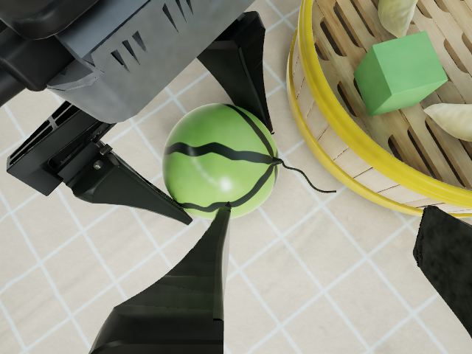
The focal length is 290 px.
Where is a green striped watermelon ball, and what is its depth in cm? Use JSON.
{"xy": [214, 160], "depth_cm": 15.1}
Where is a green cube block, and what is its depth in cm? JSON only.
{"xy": [386, 81], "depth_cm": 17.1}
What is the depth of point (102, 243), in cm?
22.0
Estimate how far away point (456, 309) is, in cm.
10.4
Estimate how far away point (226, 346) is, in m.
0.20
